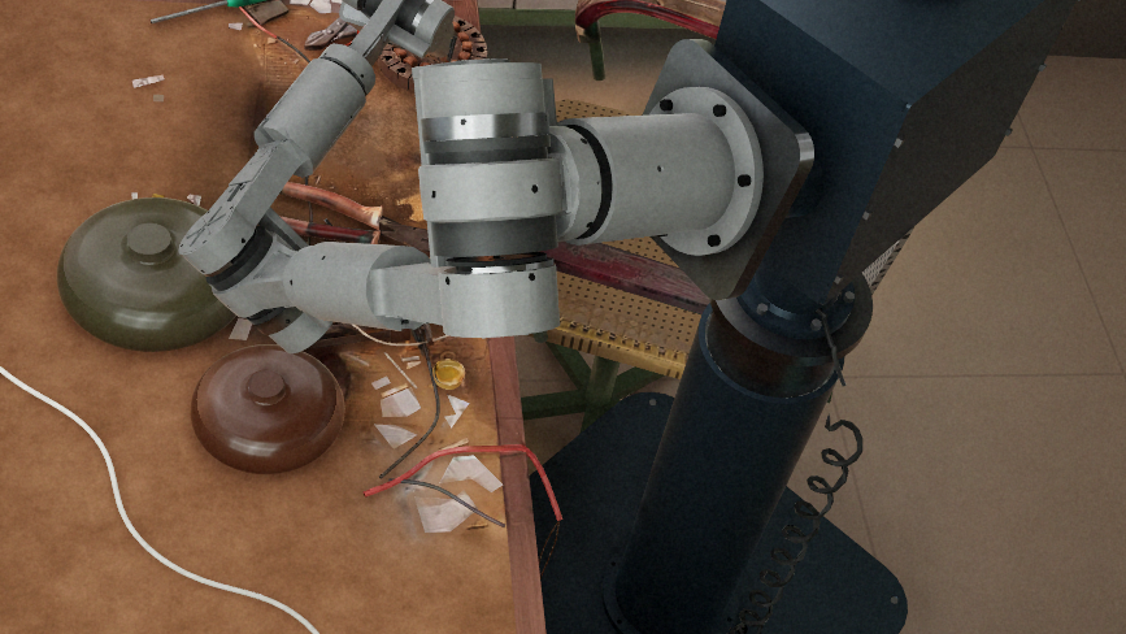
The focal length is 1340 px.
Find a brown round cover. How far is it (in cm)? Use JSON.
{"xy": [281, 411], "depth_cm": 123.5}
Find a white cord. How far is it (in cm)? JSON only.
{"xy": [160, 557], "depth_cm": 116.9}
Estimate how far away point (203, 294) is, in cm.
128.4
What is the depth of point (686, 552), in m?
1.591
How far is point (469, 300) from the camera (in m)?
0.819
